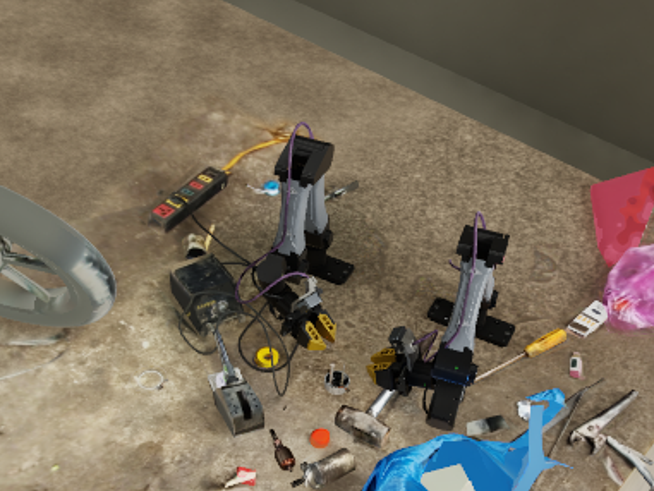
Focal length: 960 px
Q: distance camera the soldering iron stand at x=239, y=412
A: 1.93 m
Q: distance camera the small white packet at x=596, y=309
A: 2.26 m
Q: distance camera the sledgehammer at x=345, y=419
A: 1.96 m
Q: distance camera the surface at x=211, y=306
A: 2.16 m
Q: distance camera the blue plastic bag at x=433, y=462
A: 1.77 m
